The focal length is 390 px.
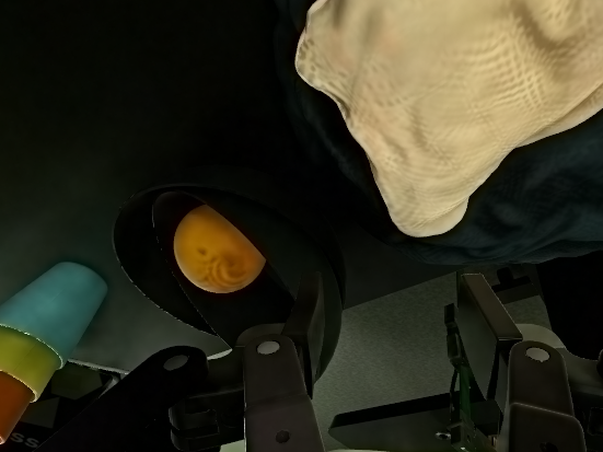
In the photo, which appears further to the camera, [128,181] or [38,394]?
[38,394]

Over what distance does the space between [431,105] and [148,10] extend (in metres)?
0.196

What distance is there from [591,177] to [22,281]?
22.11 inches

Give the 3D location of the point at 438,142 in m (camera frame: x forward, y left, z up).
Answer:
(0.143, -0.054, 0.033)

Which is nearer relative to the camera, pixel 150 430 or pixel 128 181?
pixel 150 430

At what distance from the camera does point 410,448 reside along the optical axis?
1.496 feet

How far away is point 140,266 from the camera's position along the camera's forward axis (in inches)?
13.29

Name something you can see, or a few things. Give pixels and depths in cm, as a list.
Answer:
- yellow cup (39, 361): 38.7 cm
- blue cup (39, 310): 40.1 cm

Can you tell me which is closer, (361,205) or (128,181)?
(361,205)

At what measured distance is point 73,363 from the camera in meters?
0.615

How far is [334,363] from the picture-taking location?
1911 millimetres

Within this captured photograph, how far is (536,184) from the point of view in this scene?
177 mm

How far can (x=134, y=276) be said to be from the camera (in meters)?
0.333

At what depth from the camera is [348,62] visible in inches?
5.34

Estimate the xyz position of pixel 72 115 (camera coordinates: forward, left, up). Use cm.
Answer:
(31.9, 15.8, 8.2)

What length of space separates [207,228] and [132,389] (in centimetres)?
19.8

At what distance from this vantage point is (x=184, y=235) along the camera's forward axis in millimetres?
287

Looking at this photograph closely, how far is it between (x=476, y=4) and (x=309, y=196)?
20.9 cm
